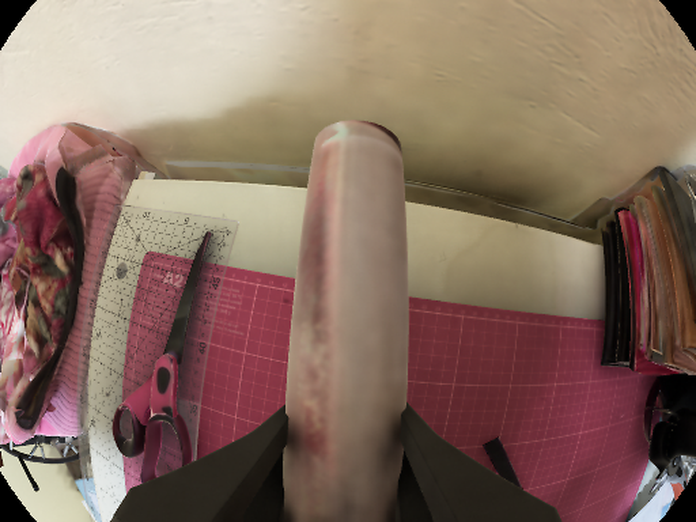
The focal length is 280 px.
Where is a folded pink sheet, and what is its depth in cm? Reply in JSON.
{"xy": [650, 355], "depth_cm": 11.5}
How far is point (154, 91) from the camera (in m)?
0.17
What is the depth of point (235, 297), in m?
0.19
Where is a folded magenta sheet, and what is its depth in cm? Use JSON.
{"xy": [635, 291], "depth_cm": 14.5}
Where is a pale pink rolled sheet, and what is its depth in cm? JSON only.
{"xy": [331, 369], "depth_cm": 7.8}
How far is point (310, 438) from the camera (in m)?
0.07
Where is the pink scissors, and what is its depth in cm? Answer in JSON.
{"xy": [155, 388], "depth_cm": 15.6}
